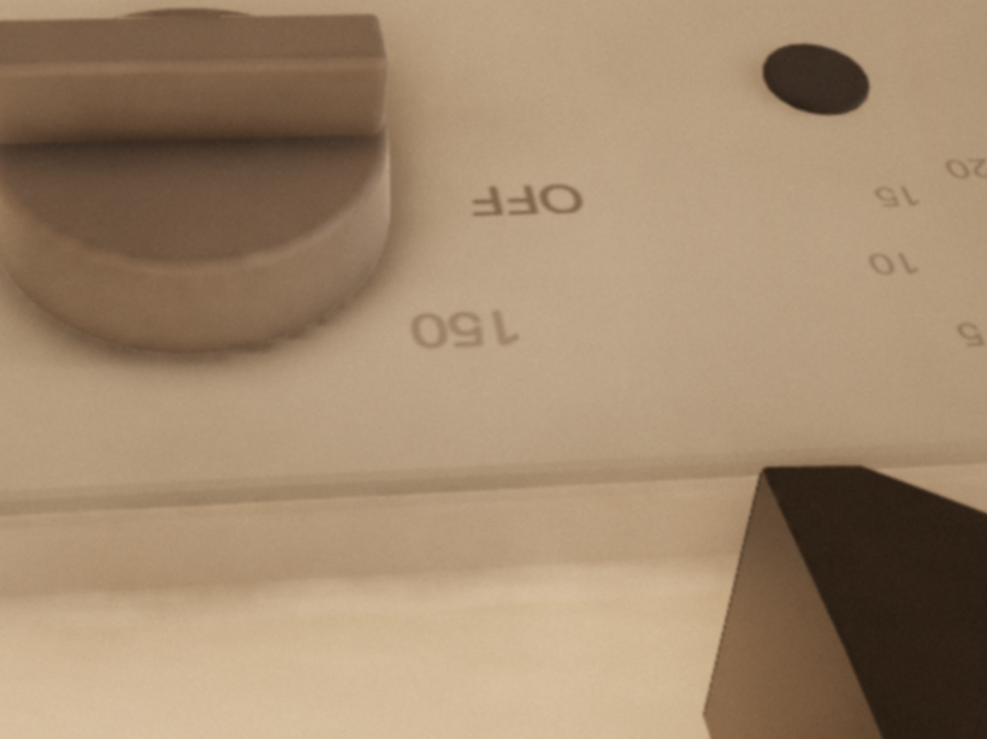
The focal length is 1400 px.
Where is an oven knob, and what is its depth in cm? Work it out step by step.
Position in the image: (175, 230)
Endpoints: (182, 8), (187, 354)
Apparent size = sqrt((187 - 182)**2 + (354 - 8)**2) = 346 px
Actual size ~ 3.0 cm
Depth = focal length * actual size / apparent size = 1400 * 3.0 / 346 = 12.1 cm
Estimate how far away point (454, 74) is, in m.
0.151
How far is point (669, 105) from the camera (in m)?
0.149
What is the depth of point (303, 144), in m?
0.126
